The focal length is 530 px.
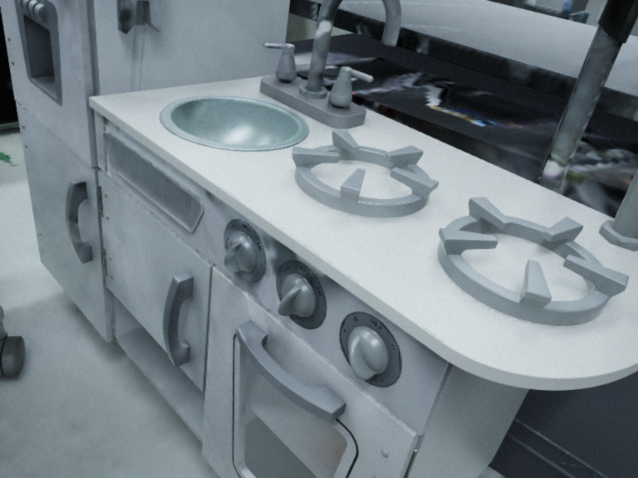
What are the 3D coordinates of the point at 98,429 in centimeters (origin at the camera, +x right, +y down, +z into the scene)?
(-31.8, 27.5, 76.8)

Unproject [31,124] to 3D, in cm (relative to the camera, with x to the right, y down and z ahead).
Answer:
(-41.6, -16.6, 77.1)

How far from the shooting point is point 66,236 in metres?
0.806

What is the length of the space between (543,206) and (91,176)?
52.9 centimetres

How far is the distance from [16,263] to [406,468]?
0.932 m

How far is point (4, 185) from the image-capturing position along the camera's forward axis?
4.211 ft

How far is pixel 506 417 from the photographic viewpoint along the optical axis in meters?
0.632

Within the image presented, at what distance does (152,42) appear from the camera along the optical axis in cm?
62.5

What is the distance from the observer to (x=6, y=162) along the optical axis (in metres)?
1.379

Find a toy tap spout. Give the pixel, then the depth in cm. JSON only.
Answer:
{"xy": [323, 42], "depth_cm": 63.3}

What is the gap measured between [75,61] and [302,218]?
1.167 ft

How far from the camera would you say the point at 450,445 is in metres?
0.473

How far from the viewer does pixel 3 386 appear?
31.74 inches

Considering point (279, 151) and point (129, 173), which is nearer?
point (279, 151)

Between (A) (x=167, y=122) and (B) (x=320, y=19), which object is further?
(B) (x=320, y=19)

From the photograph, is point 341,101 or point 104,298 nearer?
point 341,101

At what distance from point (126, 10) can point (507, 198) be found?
44.6 cm

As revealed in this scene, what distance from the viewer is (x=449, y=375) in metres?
0.356

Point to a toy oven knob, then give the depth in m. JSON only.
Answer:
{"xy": [363, 365], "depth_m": 0.380}
